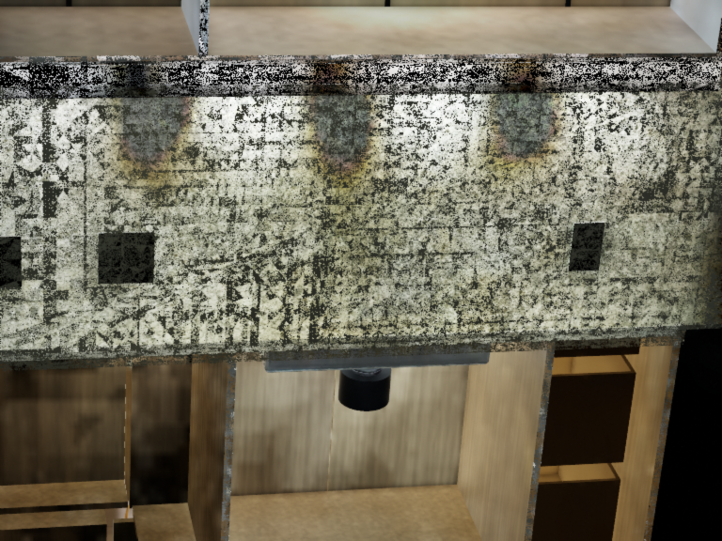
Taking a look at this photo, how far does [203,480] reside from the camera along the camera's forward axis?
4767mm

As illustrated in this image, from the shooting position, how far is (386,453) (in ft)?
16.979

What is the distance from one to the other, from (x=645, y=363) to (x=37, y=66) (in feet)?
5.321

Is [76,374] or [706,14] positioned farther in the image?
[76,374]

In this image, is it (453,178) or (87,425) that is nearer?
(453,178)

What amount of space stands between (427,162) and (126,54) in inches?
26.40

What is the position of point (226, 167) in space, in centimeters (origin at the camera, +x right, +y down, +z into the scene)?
(-27.5, -20.9, 409.5)

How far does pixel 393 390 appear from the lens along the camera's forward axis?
5.094m

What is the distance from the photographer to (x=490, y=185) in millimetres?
4233

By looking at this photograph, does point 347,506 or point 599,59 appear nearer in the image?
point 599,59

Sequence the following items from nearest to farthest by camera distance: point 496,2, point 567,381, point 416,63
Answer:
point 416,63, point 496,2, point 567,381

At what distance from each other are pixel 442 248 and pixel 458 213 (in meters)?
0.086

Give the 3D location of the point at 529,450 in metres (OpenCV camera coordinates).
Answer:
(0.386, 0.411, 4.597)

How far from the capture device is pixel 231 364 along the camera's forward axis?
4303 millimetres

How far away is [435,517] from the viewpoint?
201.18 inches

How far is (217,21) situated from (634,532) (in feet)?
5.286

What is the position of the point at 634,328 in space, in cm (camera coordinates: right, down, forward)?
(60.6, 12.8, 446.3)

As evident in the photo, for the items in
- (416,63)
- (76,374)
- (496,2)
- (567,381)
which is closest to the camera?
(416,63)

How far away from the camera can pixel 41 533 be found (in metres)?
5.008

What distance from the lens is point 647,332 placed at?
449.9 centimetres

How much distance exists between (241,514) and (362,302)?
99.1 centimetres

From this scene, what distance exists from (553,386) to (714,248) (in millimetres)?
530

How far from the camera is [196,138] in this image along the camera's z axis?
4.075 meters
